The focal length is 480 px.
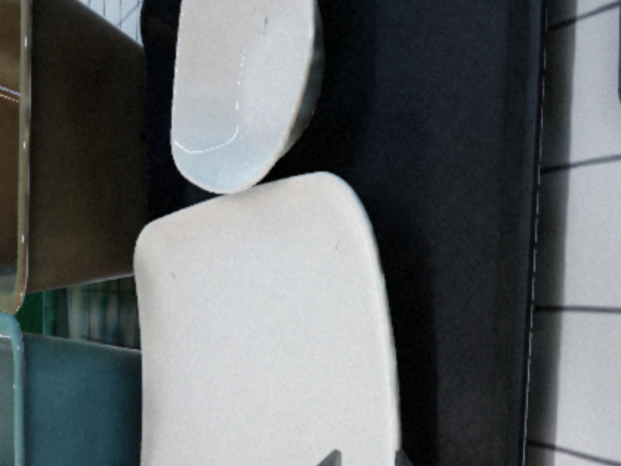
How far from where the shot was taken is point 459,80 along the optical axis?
7.44 inches

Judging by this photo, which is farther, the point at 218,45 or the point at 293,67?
the point at 218,45

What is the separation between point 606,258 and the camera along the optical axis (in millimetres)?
138

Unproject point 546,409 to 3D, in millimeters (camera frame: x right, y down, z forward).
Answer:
(80, 60, 146)

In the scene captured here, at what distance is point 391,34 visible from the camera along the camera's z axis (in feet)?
0.726

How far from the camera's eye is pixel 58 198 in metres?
0.352

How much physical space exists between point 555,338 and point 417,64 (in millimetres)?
125

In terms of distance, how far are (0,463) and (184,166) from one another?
44.6 centimetres

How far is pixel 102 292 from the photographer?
50.7 centimetres

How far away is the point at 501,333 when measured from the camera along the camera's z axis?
0.156 m

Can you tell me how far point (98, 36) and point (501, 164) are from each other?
12.25 inches

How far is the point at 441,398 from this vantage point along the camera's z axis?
6.97 inches

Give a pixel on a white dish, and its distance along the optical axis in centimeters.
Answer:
(262, 90), 29.2 centimeters

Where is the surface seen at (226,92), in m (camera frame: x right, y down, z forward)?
(-0.044, -0.079, 0.313)

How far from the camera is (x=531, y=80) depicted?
0.503 feet

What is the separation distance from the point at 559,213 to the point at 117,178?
12.42 inches

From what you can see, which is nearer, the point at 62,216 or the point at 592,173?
the point at 592,173

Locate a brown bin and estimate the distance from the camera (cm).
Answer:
(37, 86), 34.9 cm

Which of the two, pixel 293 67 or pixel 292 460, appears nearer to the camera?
pixel 292 460
